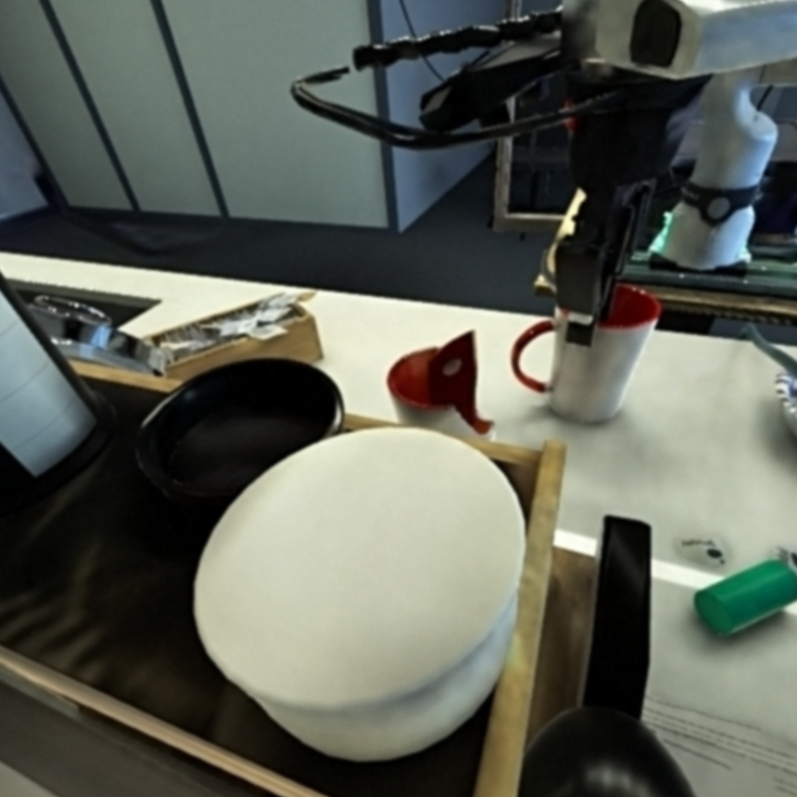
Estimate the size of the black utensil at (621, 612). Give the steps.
Real size ≈ 5.9 cm
Edges: (610, 707), (632, 519)
Apparent size = sqrt((632 - 610)^2 + (707 - 519)^2) = 189 px
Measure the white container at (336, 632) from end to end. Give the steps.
Real size ≈ 6.2 cm
Edges: (264, 709), (486, 458)
Apparent size = sqrt((486 - 264)^2 + (709 - 458)^2) = 335 px
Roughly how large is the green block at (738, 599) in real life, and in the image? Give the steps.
Real size ≈ 6.6 cm
Edges: (701, 618), (795, 573)
Apparent size = sqrt((795 - 701)^2 + (618 - 573)^2) = 104 px
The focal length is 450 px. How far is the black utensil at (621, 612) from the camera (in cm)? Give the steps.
Distance from the camera = focal length * real size / apparent size = 450 * 5.9 / 189 = 14.0 cm
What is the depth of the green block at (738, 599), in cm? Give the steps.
Distance from the camera = focal length * real size / apparent size = 450 * 6.6 / 104 = 28.6 cm
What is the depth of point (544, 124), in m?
0.21
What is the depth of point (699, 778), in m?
0.24
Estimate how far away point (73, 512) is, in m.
0.15
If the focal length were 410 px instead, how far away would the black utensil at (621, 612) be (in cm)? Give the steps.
Distance from the camera = focal length * real size / apparent size = 410 * 5.9 / 189 = 12.8 cm
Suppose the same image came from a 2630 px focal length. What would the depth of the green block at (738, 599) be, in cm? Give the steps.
Distance from the camera = focal length * real size / apparent size = 2630 * 6.6 / 104 = 166.9 cm
